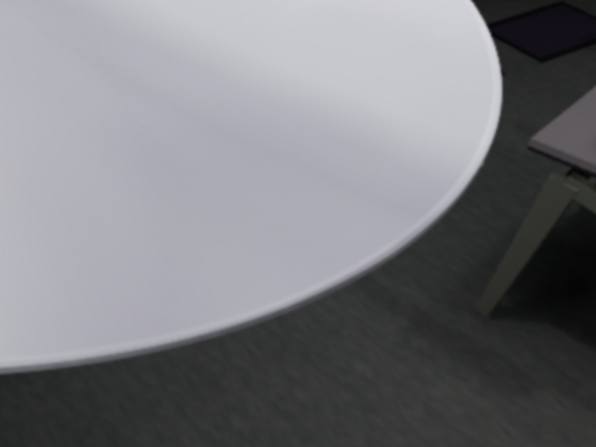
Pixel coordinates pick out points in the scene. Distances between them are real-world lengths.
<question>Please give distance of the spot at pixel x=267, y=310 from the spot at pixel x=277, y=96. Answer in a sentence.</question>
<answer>The distance is about 24 centimeters.</answer>
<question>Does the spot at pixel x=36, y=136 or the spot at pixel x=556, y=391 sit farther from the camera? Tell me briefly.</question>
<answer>the spot at pixel x=556, y=391</answer>
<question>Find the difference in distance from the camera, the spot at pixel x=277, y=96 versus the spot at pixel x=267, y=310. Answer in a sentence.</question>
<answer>The spot at pixel x=277, y=96 is farther by 19 centimeters.</answer>
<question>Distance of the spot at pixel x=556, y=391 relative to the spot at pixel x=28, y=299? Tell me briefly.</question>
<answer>Around 174 centimeters.</answer>
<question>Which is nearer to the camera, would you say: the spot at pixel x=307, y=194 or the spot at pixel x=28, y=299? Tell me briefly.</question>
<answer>Looks like the spot at pixel x=28, y=299.</answer>
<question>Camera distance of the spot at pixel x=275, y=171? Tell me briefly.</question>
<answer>Looks like 78 centimeters.</answer>
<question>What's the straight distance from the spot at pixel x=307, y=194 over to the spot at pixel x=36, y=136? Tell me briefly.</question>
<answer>19 centimeters</answer>
